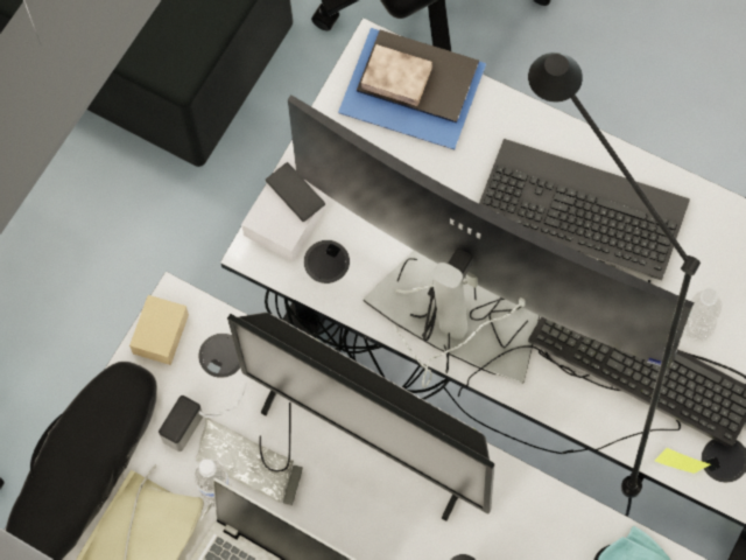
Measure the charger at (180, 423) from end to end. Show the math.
Real size ~ 10.3 cm
Endpoints: (167, 445), (194, 401)
Size in the image = sqrt((194 - 167)**2 + (445 - 401)**2) = 52 px
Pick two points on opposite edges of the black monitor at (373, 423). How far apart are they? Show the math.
Real size ~ 56.0 cm
Endpoints: (233, 342), (493, 493)
Size in the image = sqrt((493 - 233)**2 + (493 - 342)**2) = 301 px
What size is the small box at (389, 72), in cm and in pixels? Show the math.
Real size ~ 12.2 cm
Endpoints: (368, 66), (425, 84)
Size in the image = sqrt((425 - 368)**2 + (84 - 66)**2) = 60 px
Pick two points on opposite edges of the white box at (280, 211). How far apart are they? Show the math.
Real size ~ 12.7 cm
Endpoints: (257, 197), (312, 230)
Size in the image = sqrt((312 - 257)**2 + (230 - 197)**2) = 64 px
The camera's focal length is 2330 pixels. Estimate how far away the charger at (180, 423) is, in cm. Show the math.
Depth = focal length * real size / size in the image = 2330 * 10.3 / 52 = 461.5 cm
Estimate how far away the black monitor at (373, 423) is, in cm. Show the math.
Depth = focal length * real size / size in the image = 2330 * 56.0 / 301 = 433.5 cm
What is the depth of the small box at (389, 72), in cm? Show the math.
Depth = focal length * real size / size in the image = 2330 * 12.2 / 60 = 473.8 cm
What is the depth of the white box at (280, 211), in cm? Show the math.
Depth = focal length * real size / size in the image = 2330 * 12.7 / 64 = 462.4 cm
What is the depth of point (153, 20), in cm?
526.3
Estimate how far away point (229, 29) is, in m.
5.252
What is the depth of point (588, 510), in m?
4.446
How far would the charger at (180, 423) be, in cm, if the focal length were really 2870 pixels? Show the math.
Depth = focal length * real size / size in the image = 2870 * 10.3 / 52 = 568.5 cm
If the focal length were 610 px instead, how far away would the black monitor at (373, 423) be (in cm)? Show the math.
Depth = focal length * real size / size in the image = 610 * 56.0 / 301 = 113.5 cm
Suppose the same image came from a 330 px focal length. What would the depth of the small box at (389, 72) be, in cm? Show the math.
Depth = focal length * real size / size in the image = 330 * 12.2 / 60 = 67.1 cm
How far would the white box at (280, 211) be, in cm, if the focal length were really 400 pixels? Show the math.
Depth = focal length * real size / size in the image = 400 * 12.7 / 64 = 79.4 cm
